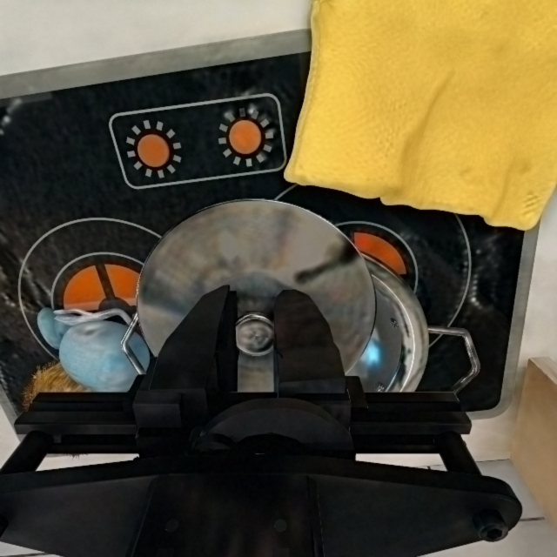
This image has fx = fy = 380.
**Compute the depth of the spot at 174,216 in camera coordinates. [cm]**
16.5 cm.

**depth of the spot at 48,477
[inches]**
2.6 in.

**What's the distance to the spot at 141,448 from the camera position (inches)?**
3.0 in.

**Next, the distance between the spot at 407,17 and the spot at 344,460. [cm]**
13.9 cm.

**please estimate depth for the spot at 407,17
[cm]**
12.8 cm.

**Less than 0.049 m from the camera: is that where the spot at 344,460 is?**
No.

